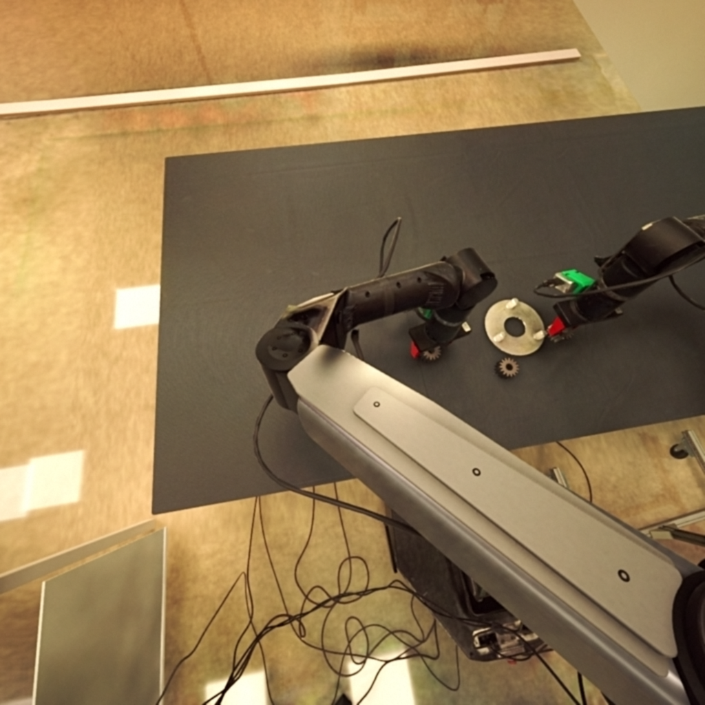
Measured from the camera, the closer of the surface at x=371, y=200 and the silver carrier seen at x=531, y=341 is the silver carrier seen at x=531, y=341.
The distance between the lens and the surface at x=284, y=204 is 30.9 inches.
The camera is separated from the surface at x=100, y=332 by 62.9 inches.
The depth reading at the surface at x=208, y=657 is 47.4 inches.
